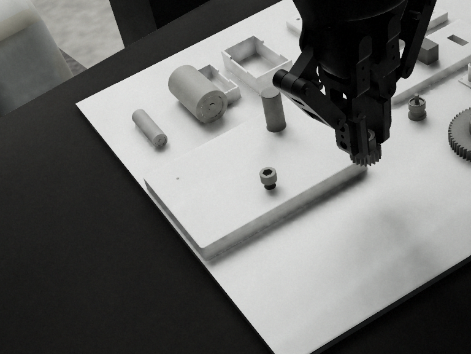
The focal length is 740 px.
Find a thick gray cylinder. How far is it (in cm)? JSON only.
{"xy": [205, 98], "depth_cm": 65.6}
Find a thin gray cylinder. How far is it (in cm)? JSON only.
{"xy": [154, 135], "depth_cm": 65.9}
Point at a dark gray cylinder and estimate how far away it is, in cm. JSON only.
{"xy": [276, 108], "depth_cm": 60.4}
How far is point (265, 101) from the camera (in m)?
0.601
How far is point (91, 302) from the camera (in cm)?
55.9
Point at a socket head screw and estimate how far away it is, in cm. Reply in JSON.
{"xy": [268, 173], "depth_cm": 57.0}
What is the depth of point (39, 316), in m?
0.562
